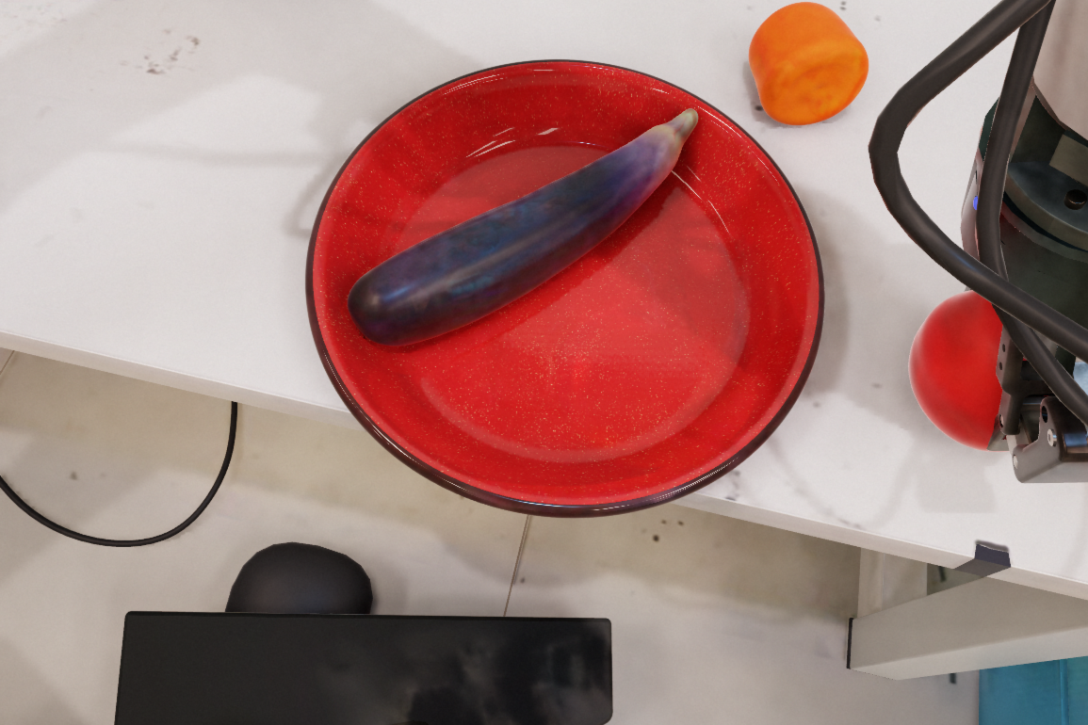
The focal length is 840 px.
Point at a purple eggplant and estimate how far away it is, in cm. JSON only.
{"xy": [417, 285], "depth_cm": 37.7}
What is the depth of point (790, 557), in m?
0.914
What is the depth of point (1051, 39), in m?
0.207
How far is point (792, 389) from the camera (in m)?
0.378
